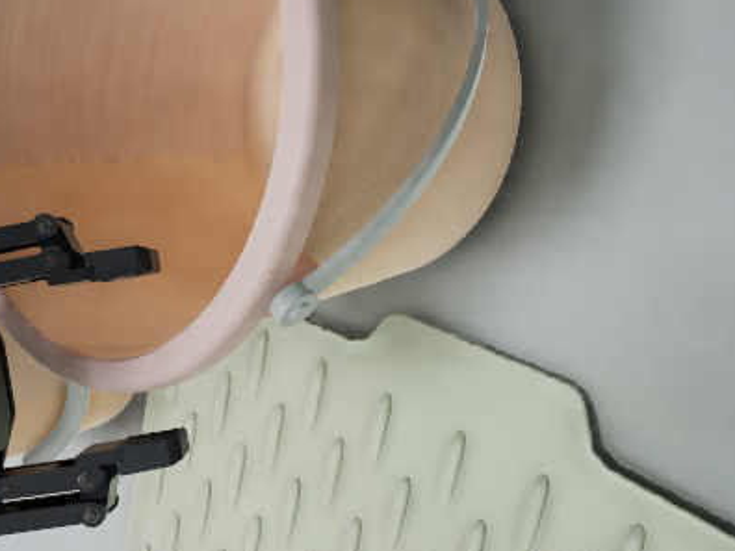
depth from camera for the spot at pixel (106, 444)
25.8 centimetres
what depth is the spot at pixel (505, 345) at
35.4 centimetres
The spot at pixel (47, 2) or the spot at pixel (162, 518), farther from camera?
The spot at pixel (162, 518)
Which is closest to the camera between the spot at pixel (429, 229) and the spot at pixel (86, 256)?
The spot at pixel (86, 256)
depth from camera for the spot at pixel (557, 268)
33.7 centimetres
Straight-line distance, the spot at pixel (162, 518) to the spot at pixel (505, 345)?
25.7 centimetres
